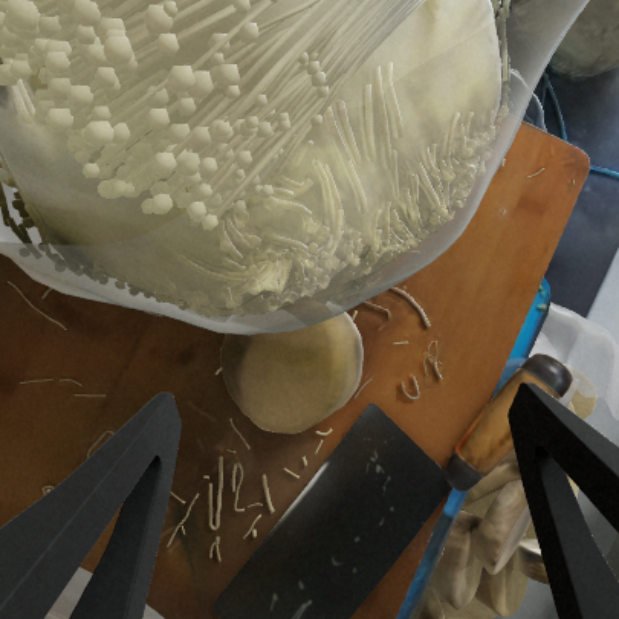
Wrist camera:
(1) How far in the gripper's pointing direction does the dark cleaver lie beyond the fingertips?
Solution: 7.1 cm
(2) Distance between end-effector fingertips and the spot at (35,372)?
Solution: 27.0 cm
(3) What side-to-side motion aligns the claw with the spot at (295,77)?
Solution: 1.3 cm left
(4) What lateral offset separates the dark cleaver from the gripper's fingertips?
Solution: 4.4 cm right
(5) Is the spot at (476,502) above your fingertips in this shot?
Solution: no
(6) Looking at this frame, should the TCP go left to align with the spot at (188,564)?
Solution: yes
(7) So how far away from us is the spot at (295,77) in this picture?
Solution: 11.2 cm
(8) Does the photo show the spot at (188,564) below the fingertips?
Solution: yes
